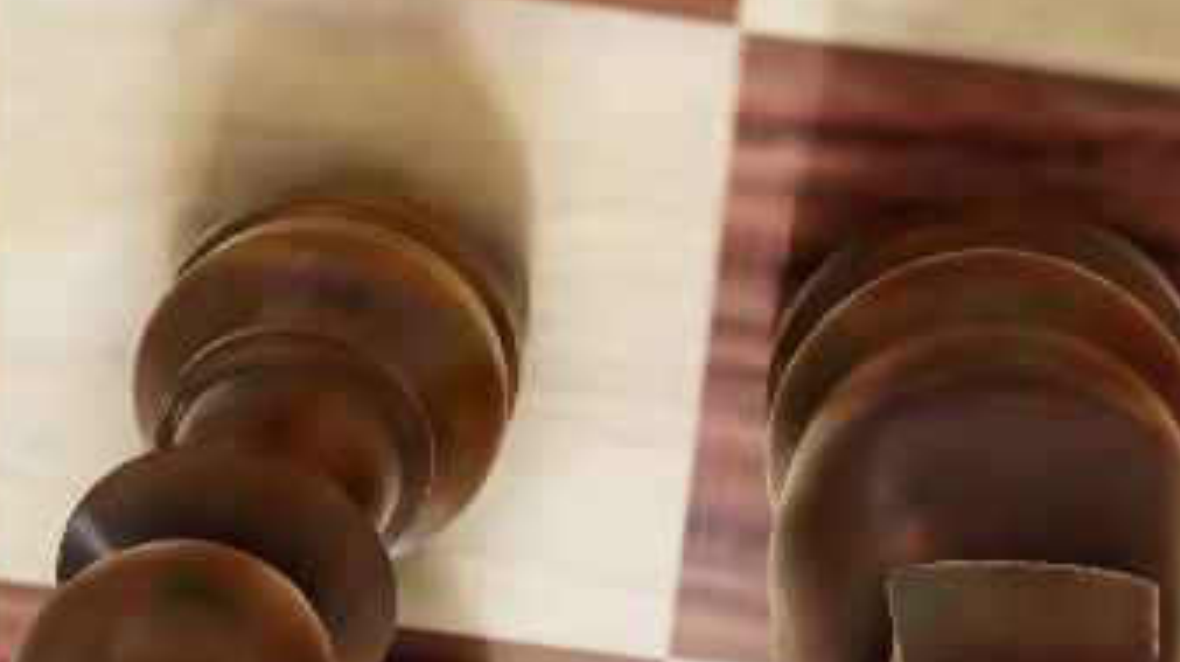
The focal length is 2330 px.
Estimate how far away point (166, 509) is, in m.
0.08
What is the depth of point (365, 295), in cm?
8.9
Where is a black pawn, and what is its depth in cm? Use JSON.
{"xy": [271, 352], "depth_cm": 8.7}
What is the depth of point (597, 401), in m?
0.10
